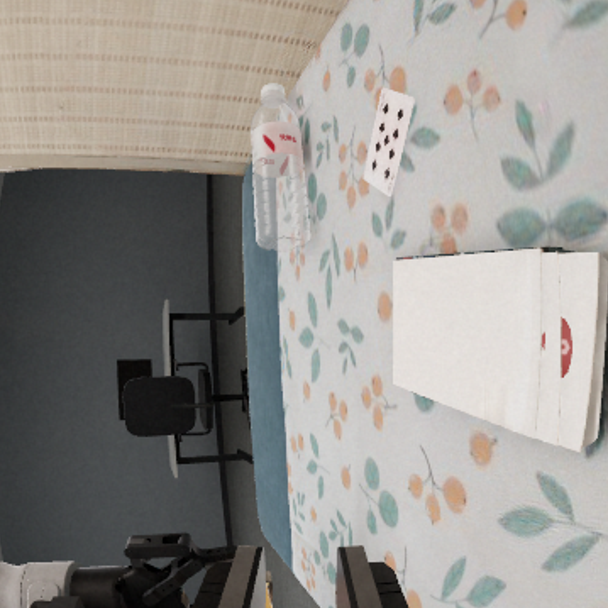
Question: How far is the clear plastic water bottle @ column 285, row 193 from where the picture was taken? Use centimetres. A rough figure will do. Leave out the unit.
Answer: 51

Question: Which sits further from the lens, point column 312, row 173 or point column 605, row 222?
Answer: point column 312, row 173

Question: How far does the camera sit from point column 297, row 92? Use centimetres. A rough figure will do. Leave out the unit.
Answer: 57

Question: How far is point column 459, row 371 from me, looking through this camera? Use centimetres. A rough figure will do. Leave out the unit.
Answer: 26

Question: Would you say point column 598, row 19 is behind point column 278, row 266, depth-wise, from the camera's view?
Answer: No

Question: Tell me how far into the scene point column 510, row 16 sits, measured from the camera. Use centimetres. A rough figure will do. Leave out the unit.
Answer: 22

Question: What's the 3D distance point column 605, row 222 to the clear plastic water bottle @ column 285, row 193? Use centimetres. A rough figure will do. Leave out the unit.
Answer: 38

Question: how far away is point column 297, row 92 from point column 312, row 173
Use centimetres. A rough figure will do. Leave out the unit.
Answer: 14

